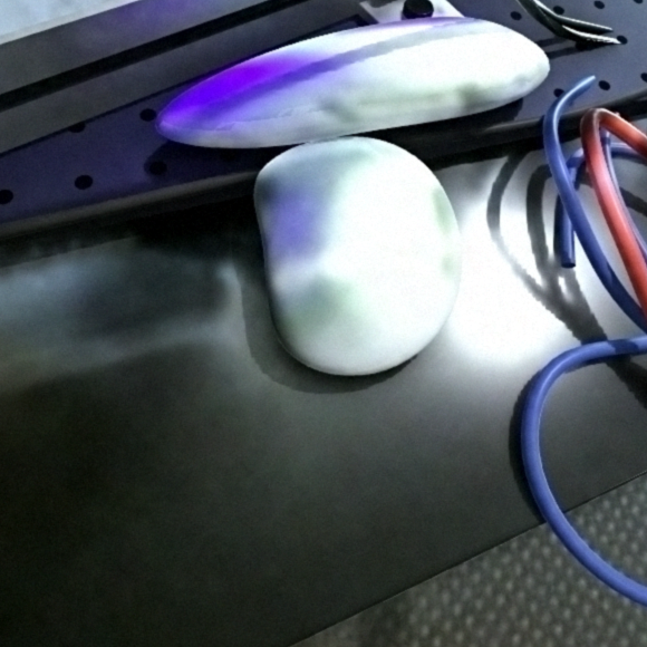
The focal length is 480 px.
- Roughly how far is the white rounded block at pixel (x=355, y=280) from the spot at pixel (x=22, y=495) in the actual scene, in m?
- 0.119 m.
- Could you estimate how far the spot at pixel (x=22, y=495) is from the camera, in m?
- 0.170 m.
- Which one is deeper in the image, the spot at pixel (x=476, y=189) or the white rounded block at pixel (x=355, y=280)?
- The spot at pixel (x=476, y=189).
- Determine whether the spot at pixel (x=146, y=615) is positioned at a distance of less than 0.1 m from the camera. (yes/no)
- No.
- depth from camera for the spot at pixel (x=595, y=494)
Measure in m.
- 0.167 m.
- Estimate the distance from the camera to the spot at pixel (x=303, y=271). Measure in m.
- 0.159 m.
